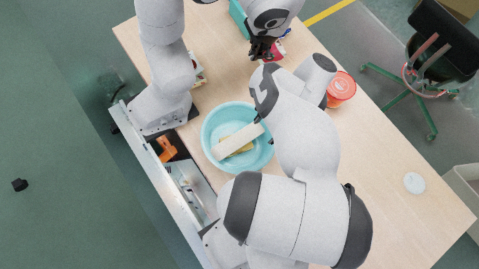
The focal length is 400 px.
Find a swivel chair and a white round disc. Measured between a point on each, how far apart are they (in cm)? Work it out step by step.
Swivel chair: at (453, 52), depth ~ 139.1 cm
White round disc: at (409, 179), depth ~ 131.3 cm
Difference across the image ~ 46.9 cm
Depth difference = 139.1 - 131.3 = 7.8 cm
Straight-line distance = sqrt(difference across the image**2 + depth difference**2) = sqrt(46.9**2 + 7.8**2) = 47.5 cm
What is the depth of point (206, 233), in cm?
117.9
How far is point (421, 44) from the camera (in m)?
1.76
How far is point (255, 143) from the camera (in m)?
1.34
